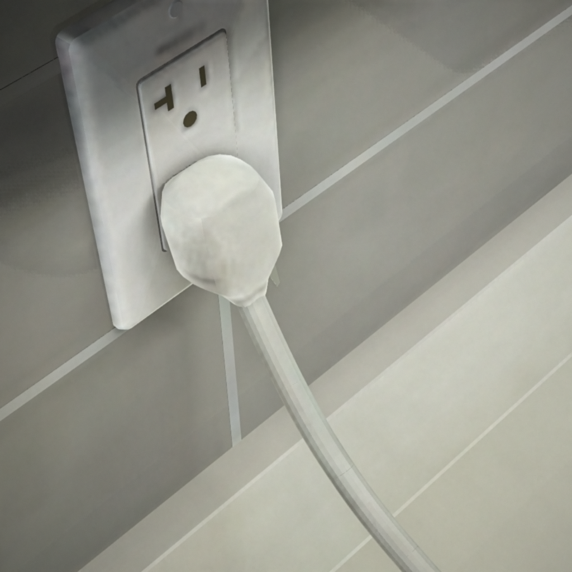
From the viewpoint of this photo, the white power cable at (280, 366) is 44 centimetres away.
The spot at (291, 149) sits 46 centimetres from the camera.
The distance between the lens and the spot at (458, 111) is 53 centimetres.
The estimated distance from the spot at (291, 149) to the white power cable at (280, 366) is 7 centimetres.
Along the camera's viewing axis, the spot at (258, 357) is 51 centimetres out.
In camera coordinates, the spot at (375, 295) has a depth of 56 centimetres.
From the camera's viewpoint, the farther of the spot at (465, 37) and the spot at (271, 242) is the spot at (465, 37).
